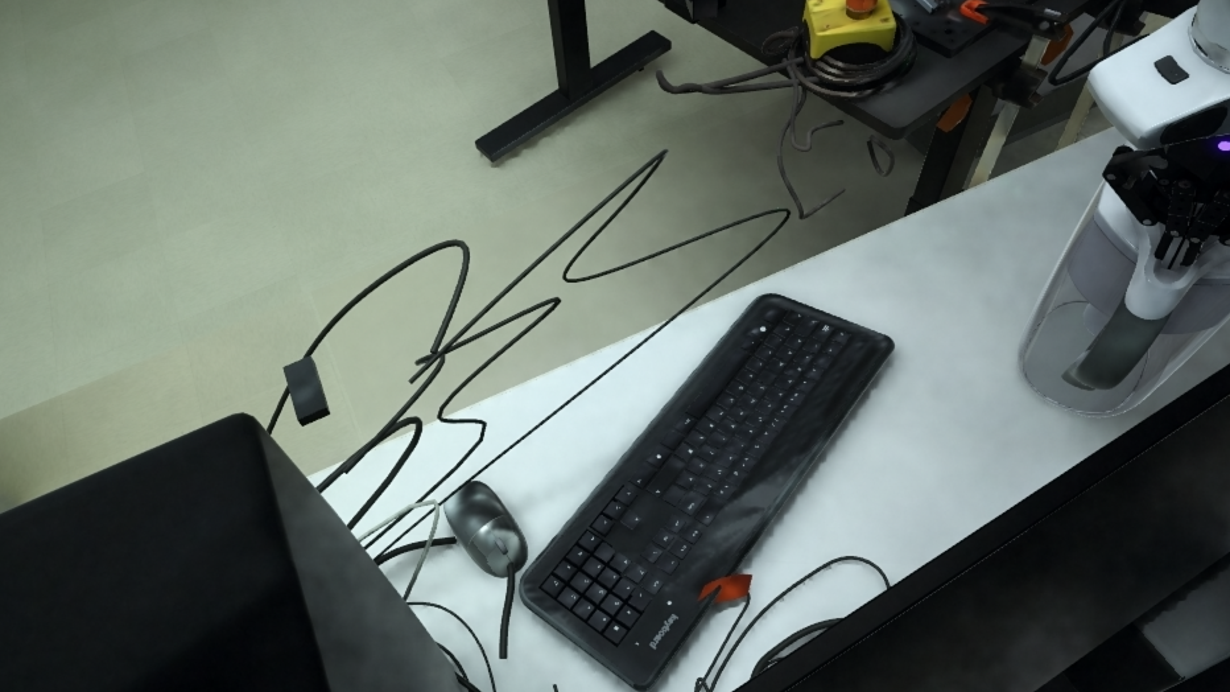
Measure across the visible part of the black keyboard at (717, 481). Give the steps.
Actual size ≈ 15.9 cm
Opposite edges: (644, 429), (771, 520)
Apparent size = √((771 − 644)² + (520 − 429)²) = 156 px
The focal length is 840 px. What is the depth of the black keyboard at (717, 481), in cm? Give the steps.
Depth = focal length × actual size ÷ apparent size = 840 × 15.9 ÷ 156 = 85.6 cm
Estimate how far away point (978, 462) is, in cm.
83.4
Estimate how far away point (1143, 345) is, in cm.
65.5
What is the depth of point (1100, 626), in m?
0.358
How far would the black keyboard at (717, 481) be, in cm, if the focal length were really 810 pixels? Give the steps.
Depth = focal length × actual size ÷ apparent size = 810 × 15.9 ÷ 156 = 82.6 cm
